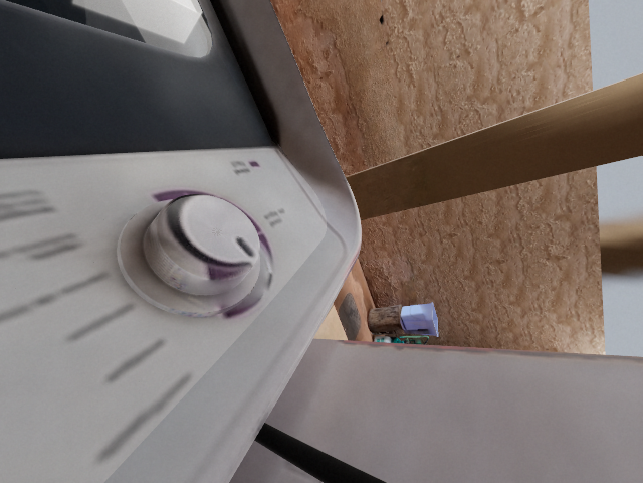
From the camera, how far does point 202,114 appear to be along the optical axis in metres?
0.158

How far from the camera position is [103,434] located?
0.065 metres

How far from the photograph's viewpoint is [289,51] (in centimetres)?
19.9

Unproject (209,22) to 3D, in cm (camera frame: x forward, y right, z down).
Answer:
(18.4, -9.1, -17.8)

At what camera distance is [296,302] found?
13.1cm

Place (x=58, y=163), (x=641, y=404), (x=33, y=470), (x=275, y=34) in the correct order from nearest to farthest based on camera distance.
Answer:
(x=33, y=470) → (x=58, y=163) → (x=641, y=404) → (x=275, y=34)

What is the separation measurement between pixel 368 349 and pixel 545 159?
1306mm

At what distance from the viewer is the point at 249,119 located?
7.72 inches

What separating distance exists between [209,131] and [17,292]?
13.1 cm

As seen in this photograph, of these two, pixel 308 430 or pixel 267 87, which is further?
pixel 267 87

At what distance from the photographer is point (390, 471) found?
12.3cm

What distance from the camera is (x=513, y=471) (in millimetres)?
107

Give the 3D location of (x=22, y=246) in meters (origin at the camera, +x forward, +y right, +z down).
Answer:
(0.073, -0.097, 0.001)

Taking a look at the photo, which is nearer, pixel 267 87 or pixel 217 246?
pixel 217 246

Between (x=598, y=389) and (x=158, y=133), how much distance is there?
0.936ft

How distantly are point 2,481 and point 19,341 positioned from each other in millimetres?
32

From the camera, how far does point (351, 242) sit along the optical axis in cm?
19.7
